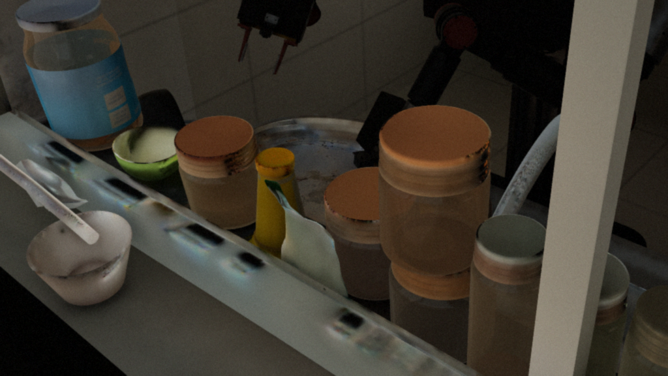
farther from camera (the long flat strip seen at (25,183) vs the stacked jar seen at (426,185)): The long flat strip
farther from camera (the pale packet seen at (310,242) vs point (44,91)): Point (44,91)
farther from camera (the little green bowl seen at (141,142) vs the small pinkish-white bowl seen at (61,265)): The little green bowl
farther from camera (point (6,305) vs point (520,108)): Point (520,108)
